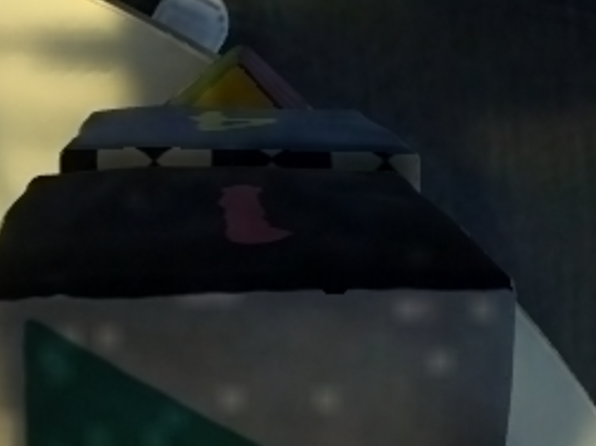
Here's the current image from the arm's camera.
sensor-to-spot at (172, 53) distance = 13.9 inches
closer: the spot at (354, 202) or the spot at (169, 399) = the spot at (169, 399)
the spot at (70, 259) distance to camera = 5.6 inches
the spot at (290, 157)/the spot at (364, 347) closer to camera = the spot at (364, 347)
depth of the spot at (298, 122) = 9.7 inches
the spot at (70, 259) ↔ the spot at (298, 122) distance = 4.4 inches
